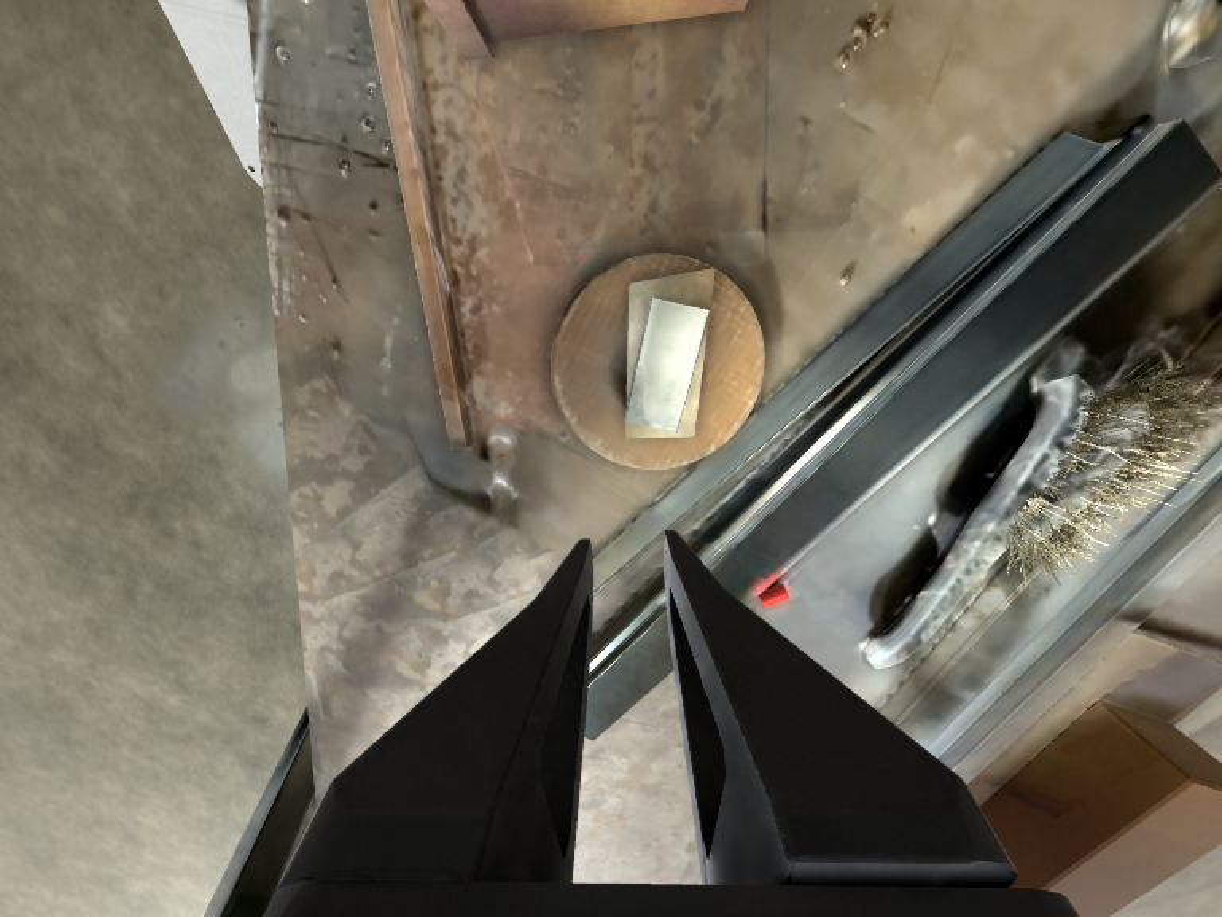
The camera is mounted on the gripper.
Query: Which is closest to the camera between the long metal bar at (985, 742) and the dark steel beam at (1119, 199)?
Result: dark steel beam
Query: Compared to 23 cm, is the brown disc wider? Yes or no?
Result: No.
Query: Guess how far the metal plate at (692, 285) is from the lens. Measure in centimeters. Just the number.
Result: 25.6
